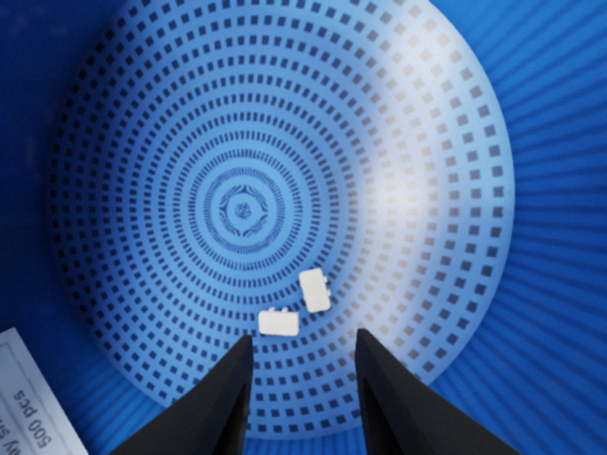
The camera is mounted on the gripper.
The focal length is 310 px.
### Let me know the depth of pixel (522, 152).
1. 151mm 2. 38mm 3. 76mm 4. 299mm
1.

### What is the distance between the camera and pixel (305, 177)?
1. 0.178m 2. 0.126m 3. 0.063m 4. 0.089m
1.

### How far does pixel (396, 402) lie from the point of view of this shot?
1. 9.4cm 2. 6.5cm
2.

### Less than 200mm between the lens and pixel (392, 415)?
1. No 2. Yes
2.

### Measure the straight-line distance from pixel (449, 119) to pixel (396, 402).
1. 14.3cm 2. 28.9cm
1.

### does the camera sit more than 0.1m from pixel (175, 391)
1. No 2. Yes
2.

